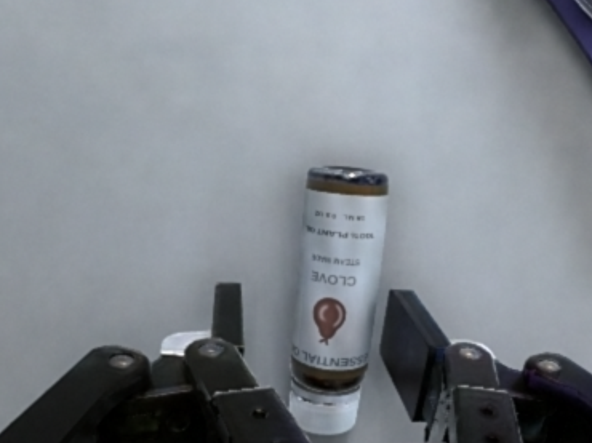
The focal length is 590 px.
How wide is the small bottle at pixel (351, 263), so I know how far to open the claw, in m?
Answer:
0.023 meters or so.
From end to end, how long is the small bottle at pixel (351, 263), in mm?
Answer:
Around 64 millimeters long.
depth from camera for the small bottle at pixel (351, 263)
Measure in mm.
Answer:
154 millimeters or so.
